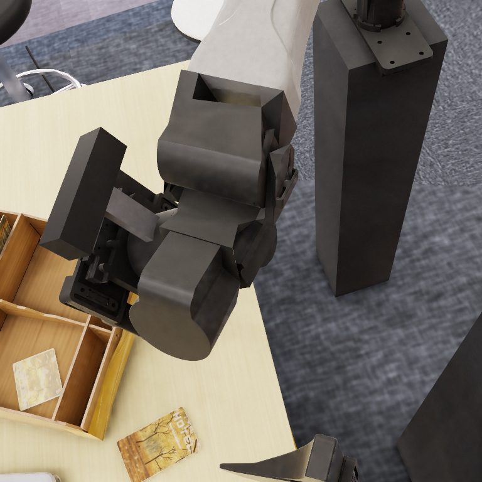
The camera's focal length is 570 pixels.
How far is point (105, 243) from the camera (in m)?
0.432
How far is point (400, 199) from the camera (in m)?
1.081
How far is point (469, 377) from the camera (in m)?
0.663
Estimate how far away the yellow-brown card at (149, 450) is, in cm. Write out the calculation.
True size ~ 7.4 cm
Edge pixels: (124, 464), (192, 427)
Size in the image = sqrt((192 - 124)**2 + (464 - 427)**2) = 77 px
Depth = focal length * true size / size in the image = 570 * 7.4 / 77 = 54.8 cm
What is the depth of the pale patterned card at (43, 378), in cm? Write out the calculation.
True size ~ 4.3 cm
Edge pixels: (15, 384), (59, 375)
Size in the image = sqrt((59 - 15)**2 + (384 - 375)**2) = 45 px
Depth = focal length * true size / size in the image = 570 * 4.3 / 45 = 54.5 cm
